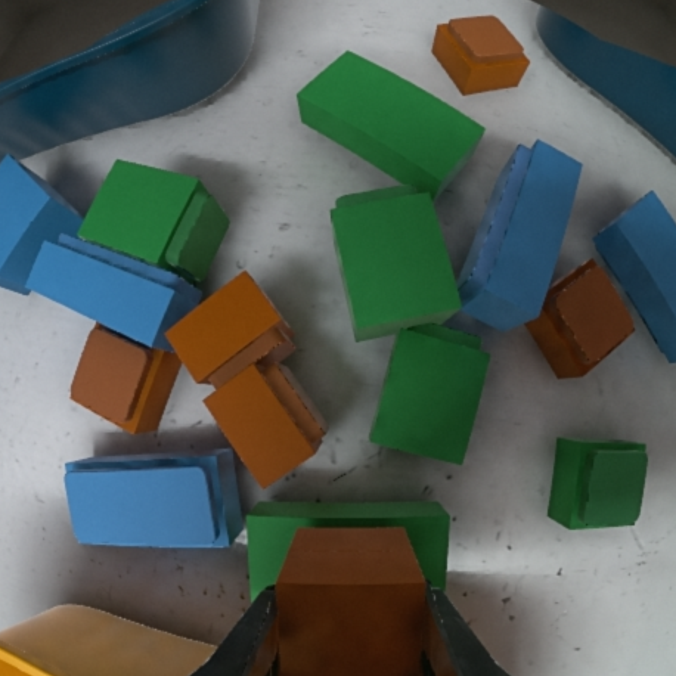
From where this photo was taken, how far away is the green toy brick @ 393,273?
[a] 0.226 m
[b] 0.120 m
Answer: [b]
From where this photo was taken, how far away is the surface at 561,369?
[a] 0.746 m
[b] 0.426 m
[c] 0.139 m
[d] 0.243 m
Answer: [c]
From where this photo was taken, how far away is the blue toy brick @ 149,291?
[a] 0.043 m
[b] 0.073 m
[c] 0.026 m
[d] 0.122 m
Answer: [d]
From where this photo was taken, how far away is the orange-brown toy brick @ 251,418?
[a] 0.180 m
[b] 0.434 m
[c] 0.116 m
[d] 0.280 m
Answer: [c]
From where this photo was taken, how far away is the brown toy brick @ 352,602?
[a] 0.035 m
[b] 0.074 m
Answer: [b]
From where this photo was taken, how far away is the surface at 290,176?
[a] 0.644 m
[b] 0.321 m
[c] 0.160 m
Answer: [c]
